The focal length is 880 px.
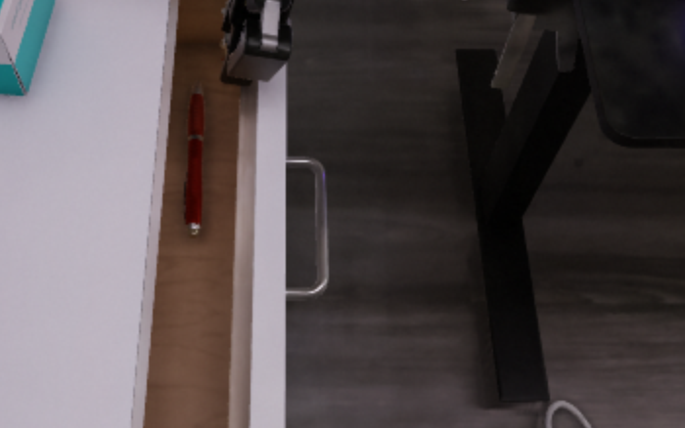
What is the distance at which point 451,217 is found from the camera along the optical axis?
1.453 m

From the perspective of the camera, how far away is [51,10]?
1.696ft

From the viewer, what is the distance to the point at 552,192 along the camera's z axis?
1.487 m

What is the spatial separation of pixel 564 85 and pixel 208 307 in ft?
1.894

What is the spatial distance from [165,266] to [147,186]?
159 millimetres

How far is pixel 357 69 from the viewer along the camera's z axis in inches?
61.95

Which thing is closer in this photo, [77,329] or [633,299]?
[77,329]

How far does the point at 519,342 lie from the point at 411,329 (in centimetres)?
16.8

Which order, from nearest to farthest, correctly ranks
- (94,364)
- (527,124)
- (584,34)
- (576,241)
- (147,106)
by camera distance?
(94,364), (147,106), (584,34), (527,124), (576,241)

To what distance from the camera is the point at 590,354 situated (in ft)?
4.481

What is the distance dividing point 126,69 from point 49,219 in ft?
0.337

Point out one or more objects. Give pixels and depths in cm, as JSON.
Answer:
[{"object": "red pen", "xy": [194, 178], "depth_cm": 63.9}]

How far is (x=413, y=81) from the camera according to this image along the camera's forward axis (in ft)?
5.151

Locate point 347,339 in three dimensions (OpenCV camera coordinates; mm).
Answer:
(7, 189, 1351)

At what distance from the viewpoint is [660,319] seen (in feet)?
4.589

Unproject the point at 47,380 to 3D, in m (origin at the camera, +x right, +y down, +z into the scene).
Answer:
(-0.142, 0.080, 0.424)

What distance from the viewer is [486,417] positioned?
4.308ft
